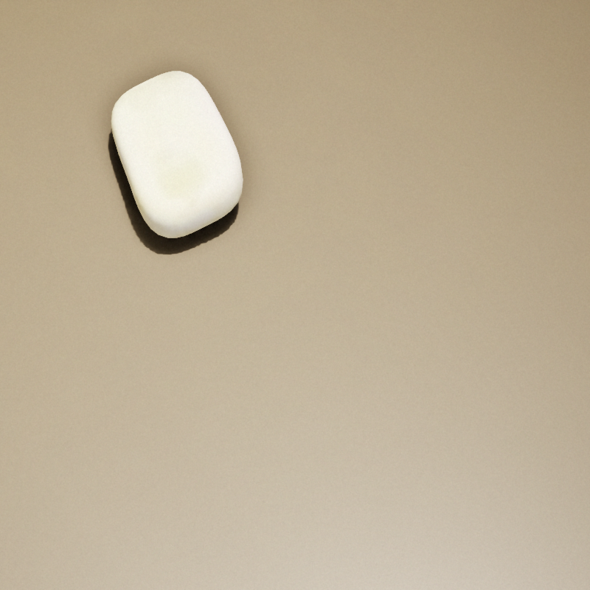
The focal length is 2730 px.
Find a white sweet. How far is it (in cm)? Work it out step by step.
Location: (172, 122)
Edge pixels: (145, 81), (207, 225)
Apparent size = √((207 − 145)² + (225 − 81)²) = 157 px
Physical size ≈ 2.6 cm
Depth = focal length × physical size / apparent size = 2730 × 2.6 / 157 = 45.2 cm
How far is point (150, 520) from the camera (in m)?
0.42
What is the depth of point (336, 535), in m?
0.42
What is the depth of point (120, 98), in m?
0.44
